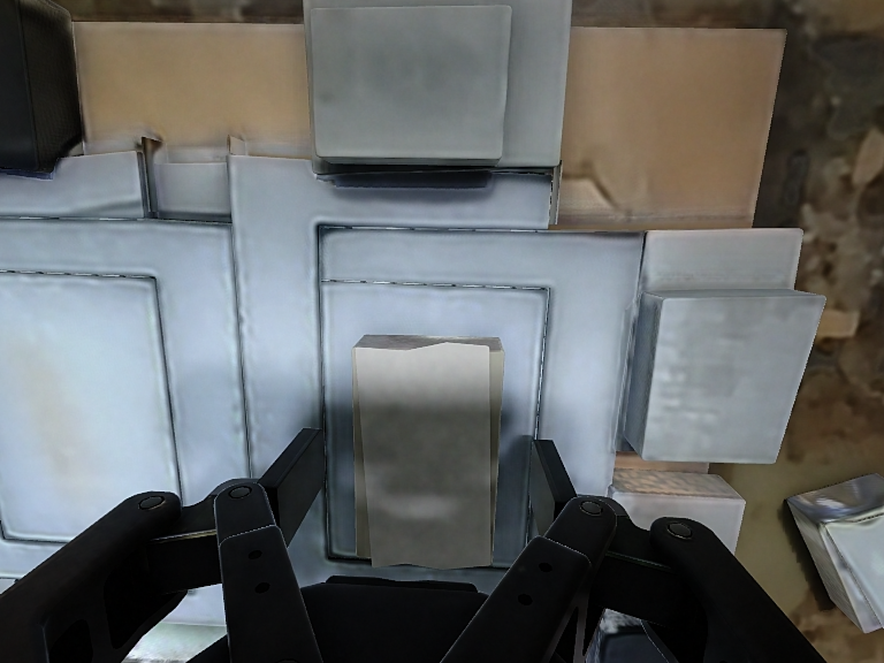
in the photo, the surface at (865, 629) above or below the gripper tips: Below.
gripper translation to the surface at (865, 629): Right: 18.7cm; down: 9.0cm; forward: 1.9cm.
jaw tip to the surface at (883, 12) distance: 22.4cm.
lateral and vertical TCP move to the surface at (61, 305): Left: 13.7cm; up: 5.1cm.
